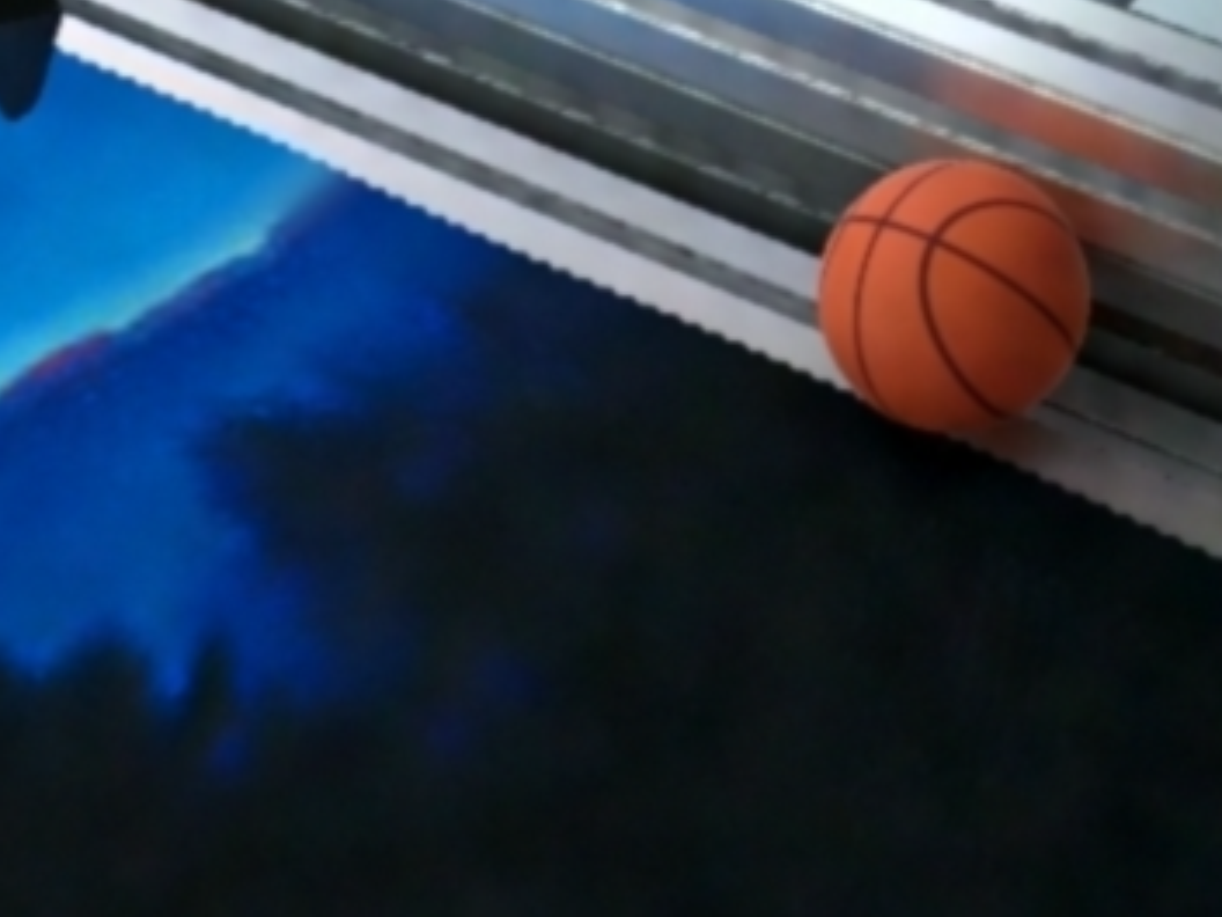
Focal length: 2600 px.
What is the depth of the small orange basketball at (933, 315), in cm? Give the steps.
Physical span ≈ 6.1 cm
Edges: (857, 392), (1048, 201)
Span in pixels = √((1048 − 857)² + (392 − 201)²) = 270 px
Depth = focal length × physical span ÷ span in pixels = 2600 × 6.1 ÷ 270 = 58.7 cm
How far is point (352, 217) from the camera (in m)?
0.65
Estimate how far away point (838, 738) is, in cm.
54.0
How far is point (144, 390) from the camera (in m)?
0.59
